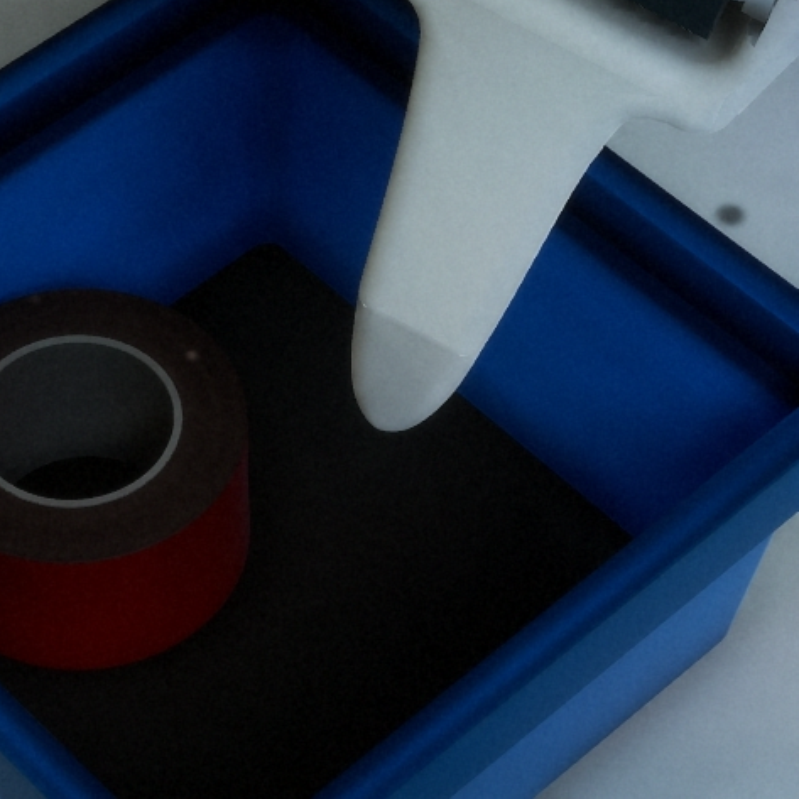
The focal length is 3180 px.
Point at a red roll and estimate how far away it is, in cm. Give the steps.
Location: (95, 588)
Endpoints: (71, 289), (79, 670)
Size in pixels = sqrt((79 - 71)^2 + (670 - 289)^2) = 381 px
Physical size ≈ 5.0 cm
Distance from the camera = focal length * physical size / size in pixels = 3180 * 5.0 / 381 = 41.7 cm
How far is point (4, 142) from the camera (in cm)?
41.0
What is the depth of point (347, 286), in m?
0.451
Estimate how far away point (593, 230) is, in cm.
40.2
